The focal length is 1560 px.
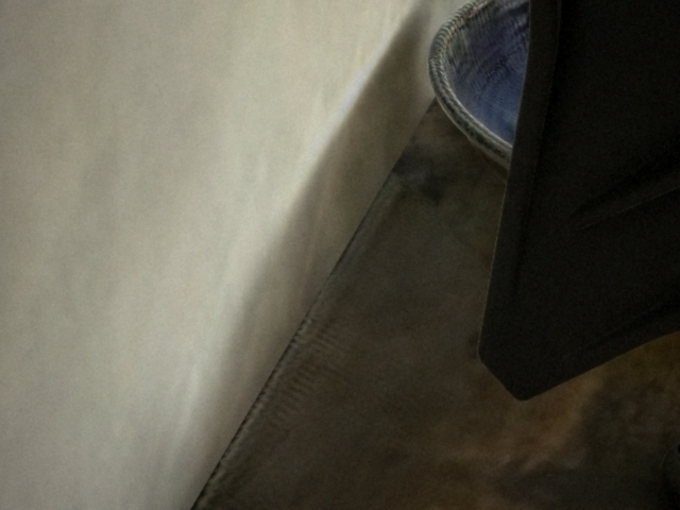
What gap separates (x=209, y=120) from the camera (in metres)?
0.437

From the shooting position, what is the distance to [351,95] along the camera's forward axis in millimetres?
573

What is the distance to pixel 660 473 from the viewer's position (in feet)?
1.453

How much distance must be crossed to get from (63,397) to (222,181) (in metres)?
0.109

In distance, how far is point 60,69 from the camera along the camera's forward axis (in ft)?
1.132

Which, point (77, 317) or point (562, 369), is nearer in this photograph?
point (562, 369)

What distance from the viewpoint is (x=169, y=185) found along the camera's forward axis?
413 millimetres

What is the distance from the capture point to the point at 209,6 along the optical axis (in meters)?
0.429

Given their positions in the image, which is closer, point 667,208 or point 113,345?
point 667,208

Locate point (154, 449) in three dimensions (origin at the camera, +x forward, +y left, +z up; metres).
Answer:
(0.420, 0.050, -0.053)

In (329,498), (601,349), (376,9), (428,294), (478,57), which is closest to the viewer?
(601,349)

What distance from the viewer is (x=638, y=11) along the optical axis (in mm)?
222

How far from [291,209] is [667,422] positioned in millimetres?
140

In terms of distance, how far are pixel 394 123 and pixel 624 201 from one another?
1.341 ft

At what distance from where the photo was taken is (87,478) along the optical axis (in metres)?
0.380

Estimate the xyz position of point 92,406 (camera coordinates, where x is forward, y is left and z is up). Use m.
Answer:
(0.379, 0.060, -0.037)

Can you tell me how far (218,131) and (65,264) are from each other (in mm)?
99

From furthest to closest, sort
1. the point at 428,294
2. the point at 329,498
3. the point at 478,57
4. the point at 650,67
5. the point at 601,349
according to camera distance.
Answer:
the point at 478,57 > the point at 428,294 > the point at 329,498 > the point at 601,349 > the point at 650,67

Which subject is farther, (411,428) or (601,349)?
(411,428)

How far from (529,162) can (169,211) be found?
7.66 inches

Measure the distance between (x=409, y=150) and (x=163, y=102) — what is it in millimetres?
257

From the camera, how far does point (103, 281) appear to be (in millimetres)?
378

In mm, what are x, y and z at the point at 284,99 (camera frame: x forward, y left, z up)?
(499, 18, 50)
